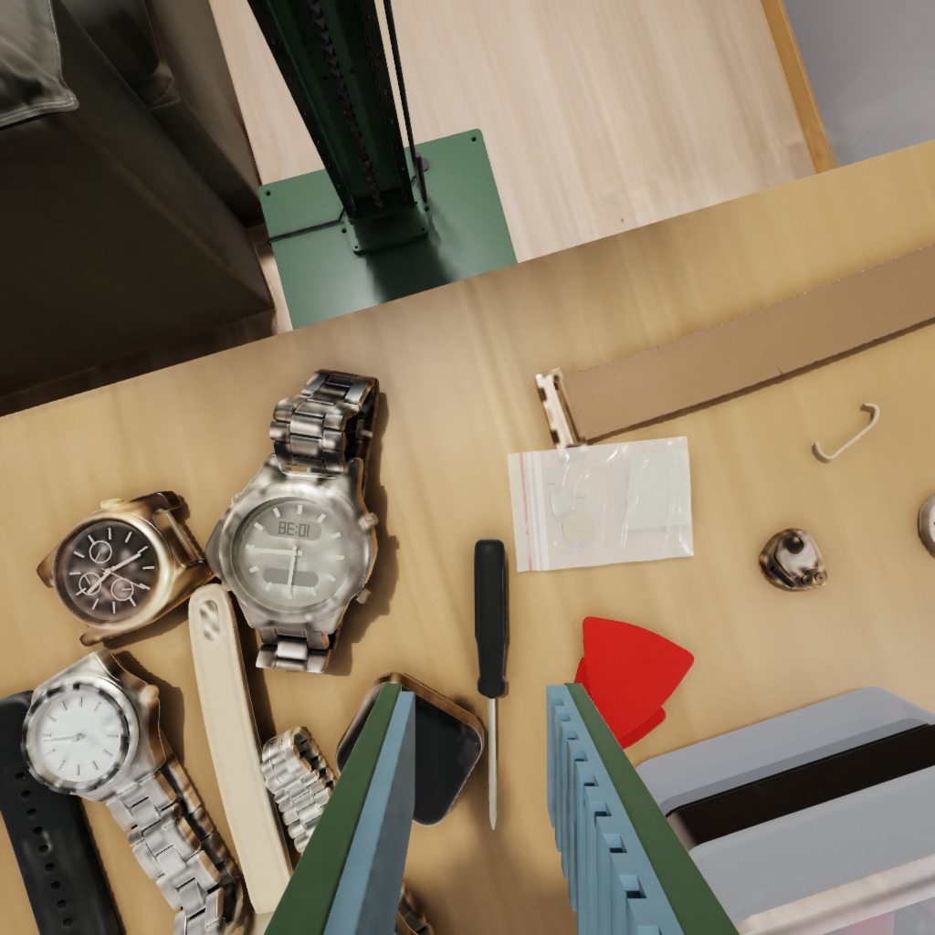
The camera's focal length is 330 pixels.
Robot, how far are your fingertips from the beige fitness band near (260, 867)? 10.6 centimeters.
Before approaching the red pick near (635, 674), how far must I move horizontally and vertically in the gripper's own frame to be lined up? Right: 5.2 centimeters, down: 1.1 centimeters.
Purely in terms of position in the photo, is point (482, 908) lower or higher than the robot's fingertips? Lower.
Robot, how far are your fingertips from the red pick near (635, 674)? 6.9 centimeters.
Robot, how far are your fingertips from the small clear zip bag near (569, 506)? 6.7 centimeters.
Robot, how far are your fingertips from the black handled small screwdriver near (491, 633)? 3.7 centimeters.
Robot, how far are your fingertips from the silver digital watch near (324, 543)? 6.2 centimeters.
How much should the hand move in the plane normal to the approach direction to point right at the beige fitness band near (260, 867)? Left: 6.9 centimeters, down: 7.0 centimeters.
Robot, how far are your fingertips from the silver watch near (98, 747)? 12.2 centimeters.
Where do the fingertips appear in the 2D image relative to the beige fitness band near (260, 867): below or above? Above.
